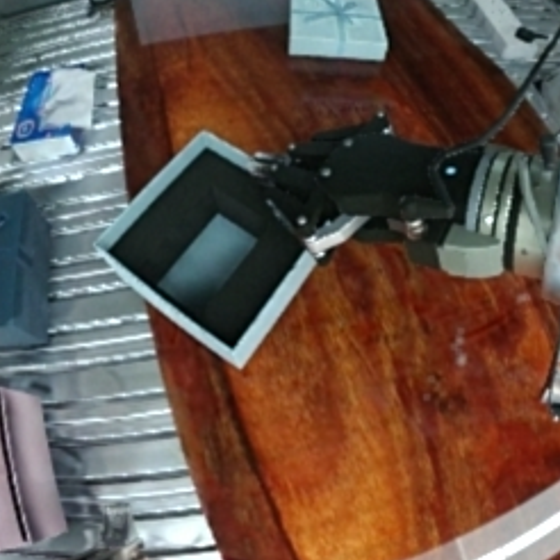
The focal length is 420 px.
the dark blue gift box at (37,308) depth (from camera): 0.39 metres
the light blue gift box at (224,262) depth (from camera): 0.39 metres
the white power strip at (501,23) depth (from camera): 0.58 metres
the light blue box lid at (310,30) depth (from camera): 0.54 metres
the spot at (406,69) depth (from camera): 0.56 metres
